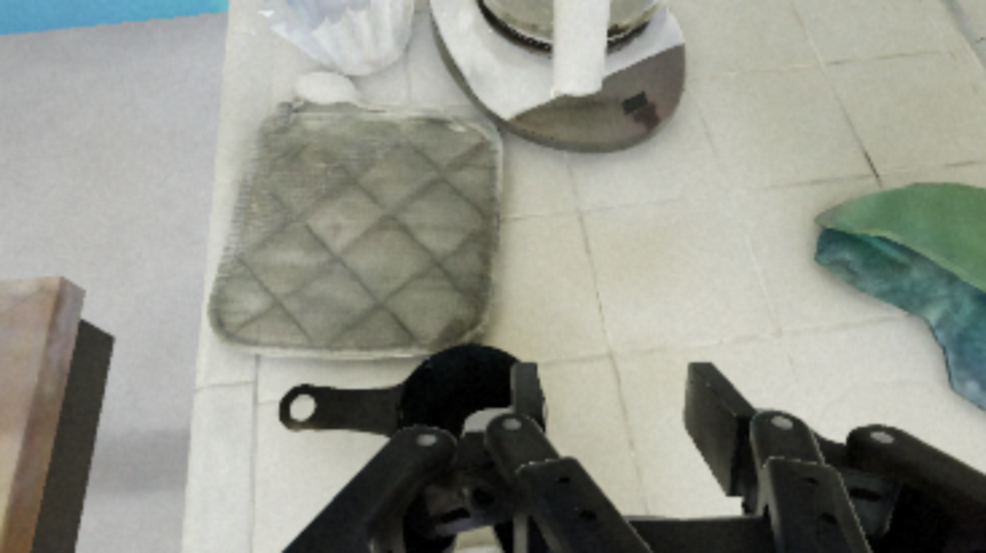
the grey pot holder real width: 0.187 metres
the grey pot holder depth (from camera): 0.380 metres
